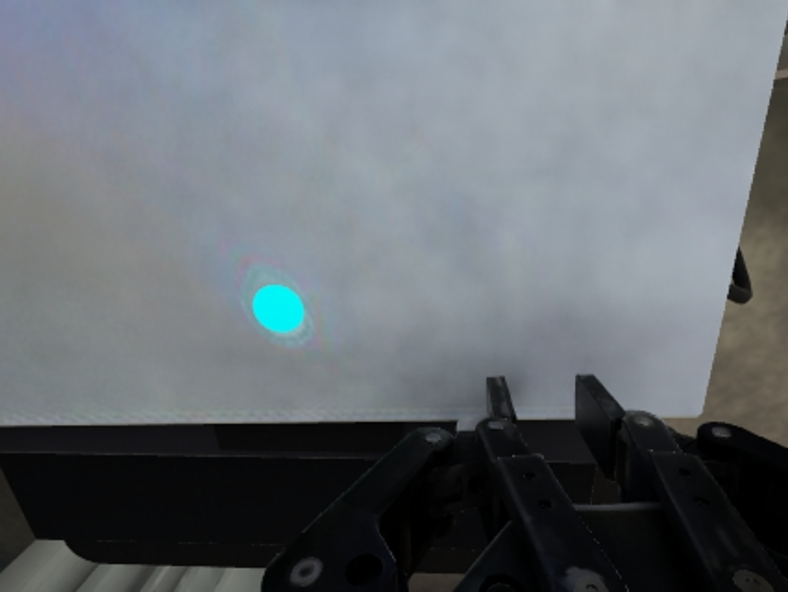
pixel column 696, row 123 distance (gripper tips): 125 mm.
pixel column 54, row 352 offset from gripper (L/R): Left: 230 mm.
fingertip plane to pixel column 54, row 352: 35 mm.
TCP correction for pixel column 507, row 63: Left: 14 mm / up: 129 mm.
pixel column 507, row 63 approach-axis distance ahead of gripper: 13 mm.
vertical fingertip jog to pixel column 54, row 352 in wrist frame: Up: 7 mm.
